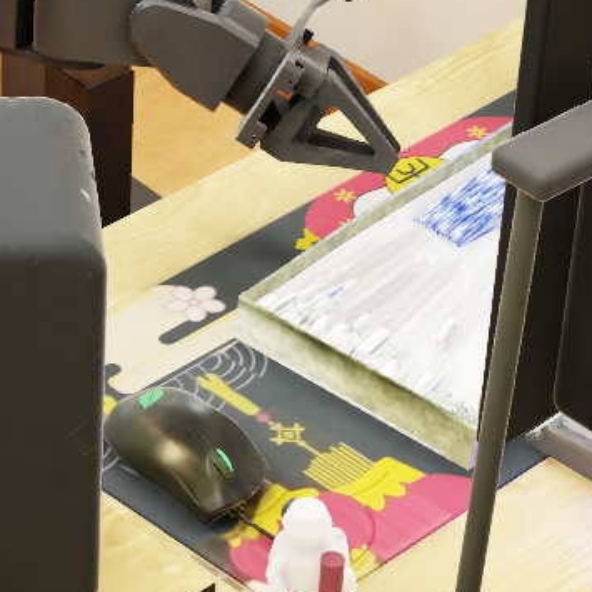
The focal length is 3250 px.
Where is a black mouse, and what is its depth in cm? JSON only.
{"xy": [215, 482], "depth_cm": 199.0}
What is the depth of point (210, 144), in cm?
376.0
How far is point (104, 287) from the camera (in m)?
1.606
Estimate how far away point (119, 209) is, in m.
2.844
